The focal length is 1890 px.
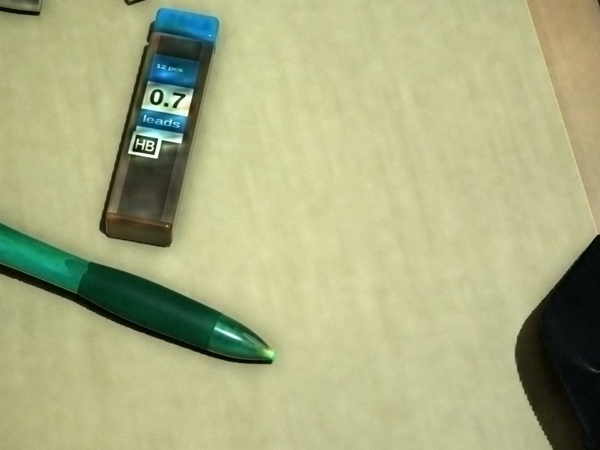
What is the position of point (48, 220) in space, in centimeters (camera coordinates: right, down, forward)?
(-7.1, -0.1, 53.2)

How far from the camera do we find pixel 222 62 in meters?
0.562

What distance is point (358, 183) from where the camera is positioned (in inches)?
21.44

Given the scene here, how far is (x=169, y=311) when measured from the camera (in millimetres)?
507

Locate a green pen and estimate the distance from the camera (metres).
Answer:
(45, 264), 0.511 metres

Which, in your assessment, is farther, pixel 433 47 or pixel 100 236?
pixel 433 47

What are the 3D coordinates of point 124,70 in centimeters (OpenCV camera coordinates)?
(-5.2, -4.6, 55.8)

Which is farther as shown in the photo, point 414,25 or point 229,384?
point 414,25

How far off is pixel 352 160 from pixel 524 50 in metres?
0.067

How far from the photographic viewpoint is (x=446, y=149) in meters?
0.552

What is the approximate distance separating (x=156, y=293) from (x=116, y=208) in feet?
0.096

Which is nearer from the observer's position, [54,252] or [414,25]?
[54,252]

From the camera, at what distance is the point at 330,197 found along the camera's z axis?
54.2 cm

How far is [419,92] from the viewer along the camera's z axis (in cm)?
56.1

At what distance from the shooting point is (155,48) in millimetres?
549

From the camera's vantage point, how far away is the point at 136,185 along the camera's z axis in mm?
526

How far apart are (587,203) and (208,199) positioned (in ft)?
0.360

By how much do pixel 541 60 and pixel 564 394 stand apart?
0.110 meters
